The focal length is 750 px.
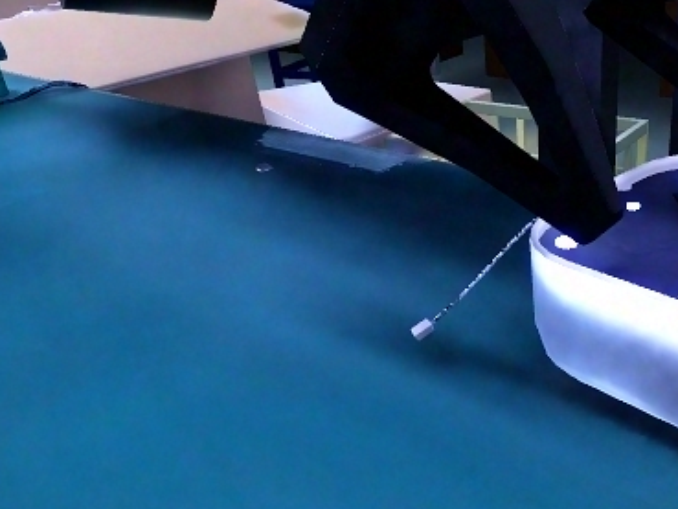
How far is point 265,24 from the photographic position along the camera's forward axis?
1211mm

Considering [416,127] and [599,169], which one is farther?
[416,127]

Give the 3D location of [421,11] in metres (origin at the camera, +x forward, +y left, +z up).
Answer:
(0.173, -0.019, 0.053)

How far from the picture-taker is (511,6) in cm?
15.1

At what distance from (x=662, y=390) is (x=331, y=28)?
0.379ft

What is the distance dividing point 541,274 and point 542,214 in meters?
0.02

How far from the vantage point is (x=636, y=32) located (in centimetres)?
23.7

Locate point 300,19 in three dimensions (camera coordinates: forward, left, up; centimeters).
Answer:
(124.1, 4.8, 35.5)

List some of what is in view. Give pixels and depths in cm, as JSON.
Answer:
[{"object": "white housing", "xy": [579, 316], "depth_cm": 17.9}]

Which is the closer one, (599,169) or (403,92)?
(599,169)

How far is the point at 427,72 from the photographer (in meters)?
0.19

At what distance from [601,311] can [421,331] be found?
61 mm

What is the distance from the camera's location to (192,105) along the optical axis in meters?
1.38

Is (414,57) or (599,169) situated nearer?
(599,169)

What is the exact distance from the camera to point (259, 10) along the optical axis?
1.27 meters

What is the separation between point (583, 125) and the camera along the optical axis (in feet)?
0.51

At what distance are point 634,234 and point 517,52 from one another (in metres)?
0.07

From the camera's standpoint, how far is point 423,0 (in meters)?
0.17
